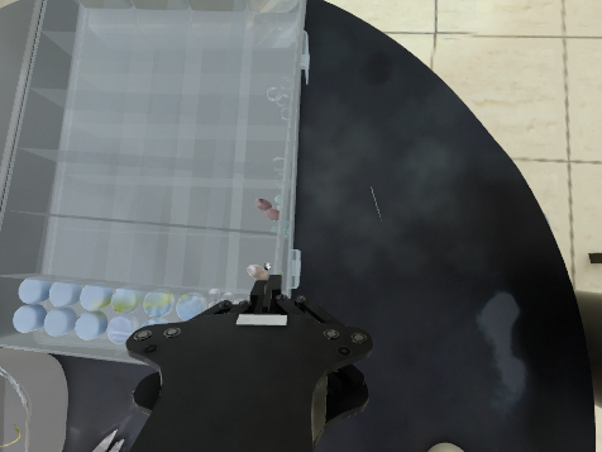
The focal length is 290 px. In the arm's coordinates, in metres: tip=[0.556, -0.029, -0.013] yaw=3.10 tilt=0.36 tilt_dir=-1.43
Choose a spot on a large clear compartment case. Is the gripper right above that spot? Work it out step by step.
Large clear compartment case: at (291, 255)
Going straight down, the gripper lands at: (275, 282)
Gap right in the picture ≈ 0.007 m
Gap up in the picture ≈ 0.019 m
Picture right, in the arm's axes = (cos(yaw), sin(yaw)) = (cos(3.10), sin(3.10)) = (-0.999, 0.042)
Picture up, in the arm's axes = (-sin(yaw), cos(yaw)) = (-0.042, -0.999)
Move = gap right * picture right + gap up * picture up = 0.007 * (-0.999, 0.042) + 0.019 * (-0.042, -0.999) = (-0.008, -0.019) m
Target = tip + move = (0.556, -0.029) + (-0.008, -0.019) = (0.548, -0.048) m
Distance to move = sqrt((-0.008)^2 + (-0.019)^2) = 0.021 m
Lined up (within 0.02 m)? 0.021 >= 0.02, so no
